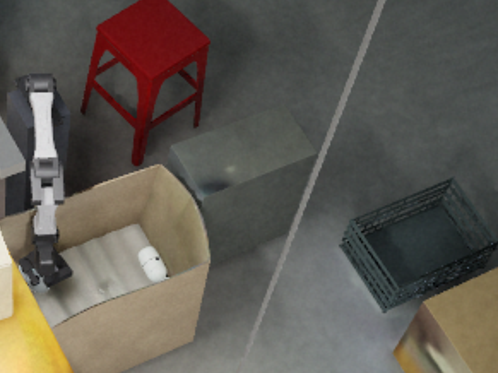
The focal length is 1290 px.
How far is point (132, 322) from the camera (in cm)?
393.8
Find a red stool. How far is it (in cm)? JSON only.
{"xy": [142, 45], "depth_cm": 429.9}
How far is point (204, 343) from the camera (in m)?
4.335
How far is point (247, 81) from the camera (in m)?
4.909
